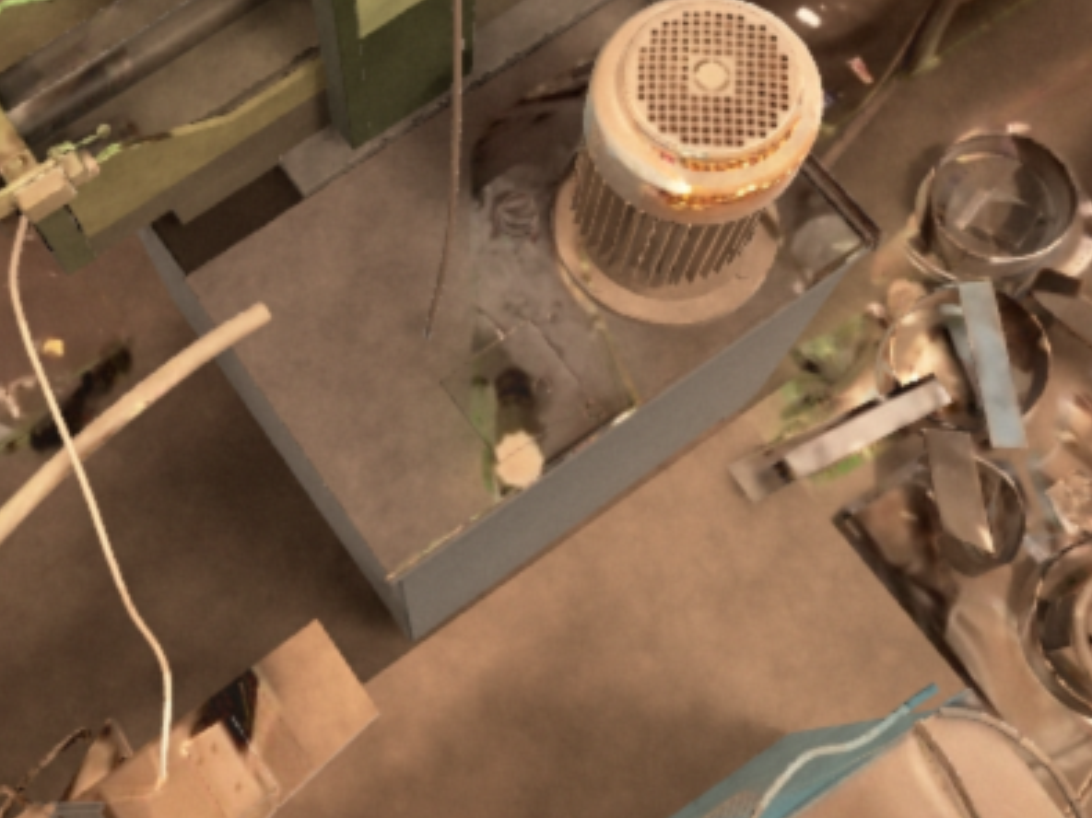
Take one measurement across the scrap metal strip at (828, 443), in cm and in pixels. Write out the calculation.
Real size ≈ 32.5 cm
Edges: (741, 484), (945, 390)
Apparent size = √((945 - 741)² + (484 - 390)²) = 225 px
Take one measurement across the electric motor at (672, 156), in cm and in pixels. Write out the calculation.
Real size ≈ 19.2 cm
Edges: (583, 127), (780, 193)
Apparent size = √((780 - 583)² + (193 - 127)²) = 208 px
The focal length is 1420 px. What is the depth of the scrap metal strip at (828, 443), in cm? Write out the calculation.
Depth = focal length × real size / apparent size = 1420 × 32.5 / 225 = 205.1 cm
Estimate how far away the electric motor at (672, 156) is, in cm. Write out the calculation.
Depth = focal length × real size / apparent size = 1420 × 19.2 / 208 = 131.1 cm
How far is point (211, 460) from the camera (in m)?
2.244
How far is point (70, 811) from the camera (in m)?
1.420
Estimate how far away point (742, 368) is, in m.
1.822
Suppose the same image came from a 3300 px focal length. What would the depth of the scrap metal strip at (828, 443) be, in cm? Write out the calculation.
Depth = focal length × real size / apparent size = 3300 × 32.5 / 225 = 476.7 cm
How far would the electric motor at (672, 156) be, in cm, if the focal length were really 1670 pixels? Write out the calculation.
Depth = focal length × real size / apparent size = 1670 × 19.2 / 208 = 154.2 cm
